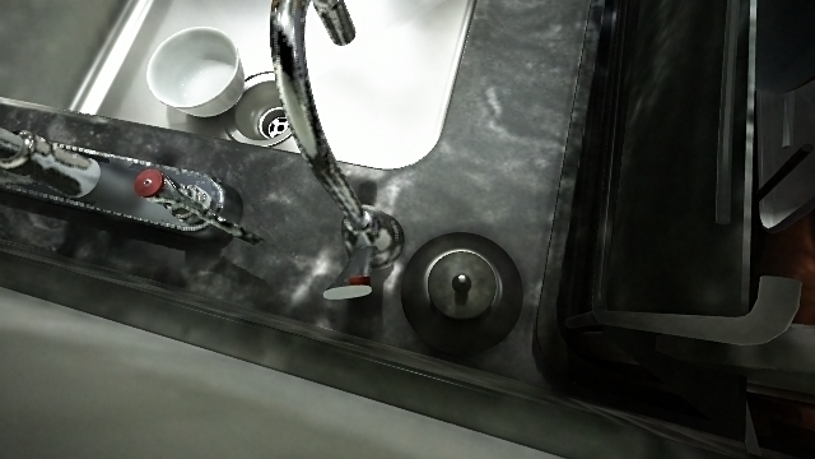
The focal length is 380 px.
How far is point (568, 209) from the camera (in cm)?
24.4
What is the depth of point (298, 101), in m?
0.130
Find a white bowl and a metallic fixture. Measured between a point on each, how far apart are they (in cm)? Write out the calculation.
White bowl: at (210, 83), depth ≈ 50.8 cm
Metallic fixture: at (175, 194), depth ≈ 22.8 cm
Gap across the image ≈ 21.6 cm
Depth gap = 50.8 − 22.8 = 28.0 cm
Distance = √(gap across the image² + depth gap²) = √(21.6² + 28.0²) = 35.4 cm
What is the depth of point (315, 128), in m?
0.137
